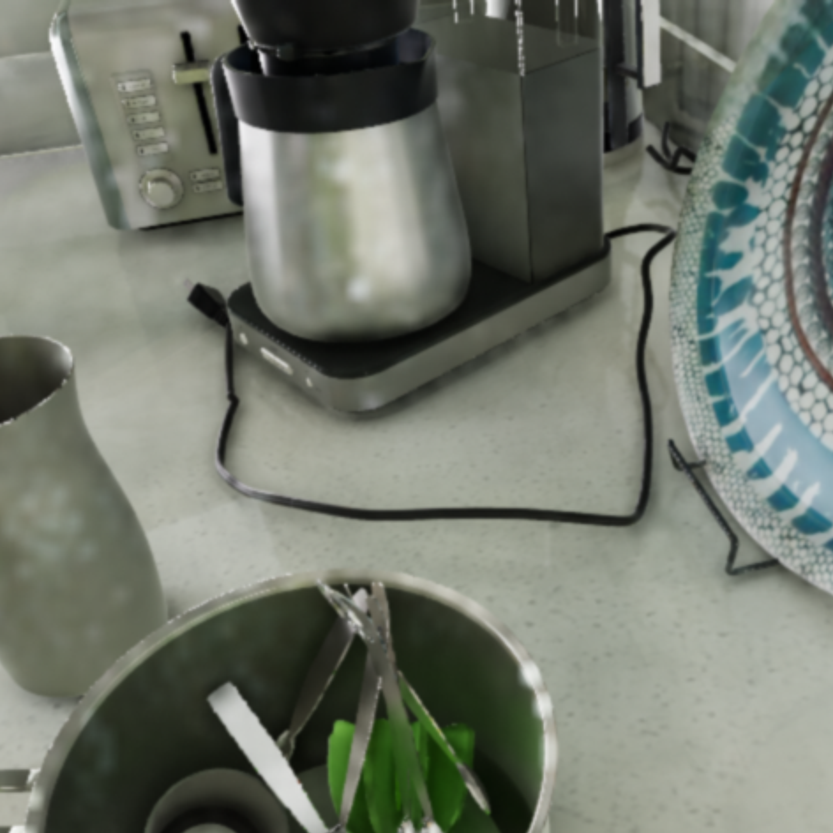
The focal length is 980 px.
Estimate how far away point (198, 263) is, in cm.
86.3
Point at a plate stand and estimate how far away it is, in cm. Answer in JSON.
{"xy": [673, 452], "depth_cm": 56.0}
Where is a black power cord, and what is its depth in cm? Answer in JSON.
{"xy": [200, 299], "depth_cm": 76.5}
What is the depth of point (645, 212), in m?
0.895
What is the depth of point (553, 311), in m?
0.731
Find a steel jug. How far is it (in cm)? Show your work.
Location: (320, 166)
Opposite edges: (323, 74), (368, 340)
Size in pixels = √((368 − 323)² + (340 − 74)²) = 270 px
True size ≈ 16.7 cm
Depth = focal length × true size / size in pixels = 980 × 16.7 / 270 = 60.6 cm
